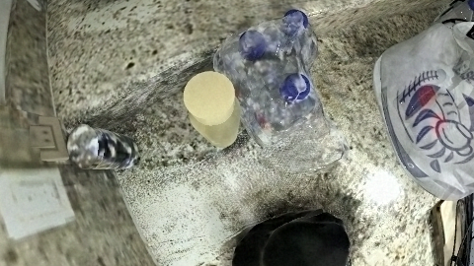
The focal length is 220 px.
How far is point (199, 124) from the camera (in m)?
0.218
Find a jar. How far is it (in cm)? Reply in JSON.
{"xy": [122, 154], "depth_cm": 34.6}
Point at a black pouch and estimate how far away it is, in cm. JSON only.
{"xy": [297, 265], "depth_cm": 25.7}
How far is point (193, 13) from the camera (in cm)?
29.5
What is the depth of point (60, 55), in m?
0.302
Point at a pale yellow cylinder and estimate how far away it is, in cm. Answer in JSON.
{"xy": [209, 117], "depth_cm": 17.6}
